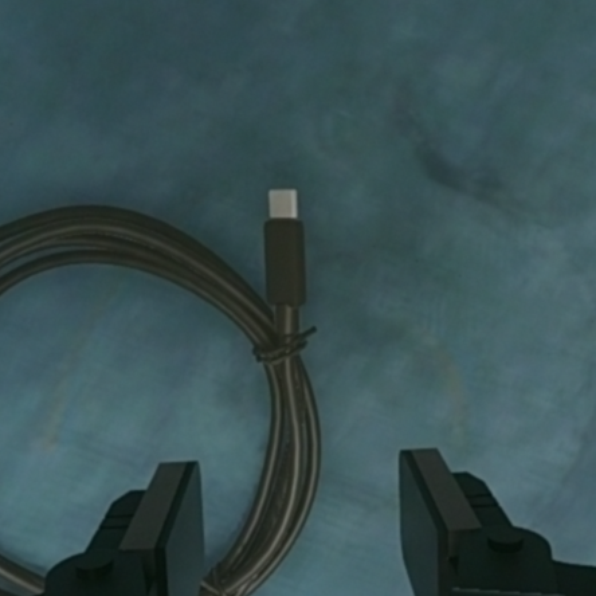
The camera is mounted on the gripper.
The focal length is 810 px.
Okay, the grey cable at (269, 340) versus the point at (493, 583): which one's closer to the camera? Reply in plain English.
Answer:
Closer: the point at (493, 583)
The point at (291, 274) and the point at (463, 575): which of them is farther from the lens? Reply in plain English.
Answer:
the point at (291, 274)
Give me the range from the camera to the point at (130, 559). In inches, please. Reply in plain English.
Answer:
I'd say 4.4in.
In this picture, how far from the camera is the point at (304, 485) (inches)? Reply in plain English.
Answer:
The depth is 8.6in.
Which is further off, the point at (53, 580) or the point at (483, 487)? Reply in plain English.
Answer:
The point at (483, 487), it's more distant.
Next, the distance between the grey cable at (269, 340) and the point at (483, 487). In inches, please. Reply in plain English.
Answer:
roughly 3.1in
